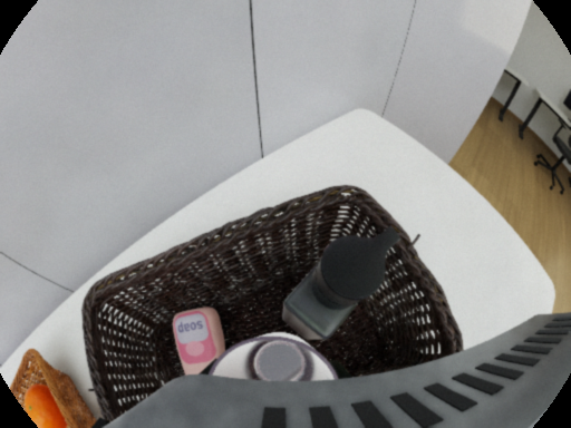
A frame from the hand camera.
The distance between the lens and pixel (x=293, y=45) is 23.1 centimetres.
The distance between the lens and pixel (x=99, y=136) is 16.3 centimetres.
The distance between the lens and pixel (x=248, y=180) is 33.2 centimetres.
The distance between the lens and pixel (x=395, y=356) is 17.2 centimetres.
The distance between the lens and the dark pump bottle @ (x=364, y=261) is 9.9 centimetres.
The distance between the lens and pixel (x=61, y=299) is 22.9 centimetres.
